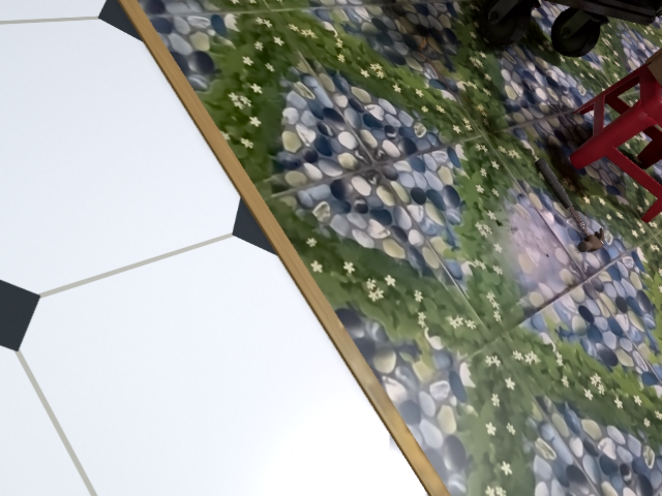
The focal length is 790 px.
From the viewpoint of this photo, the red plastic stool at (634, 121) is 1.91 m away.
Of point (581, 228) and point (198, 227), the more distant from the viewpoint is point (581, 228).
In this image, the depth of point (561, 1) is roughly 1.90 m.
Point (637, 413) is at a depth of 1.61 m.
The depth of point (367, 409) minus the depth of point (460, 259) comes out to -0.47 m.
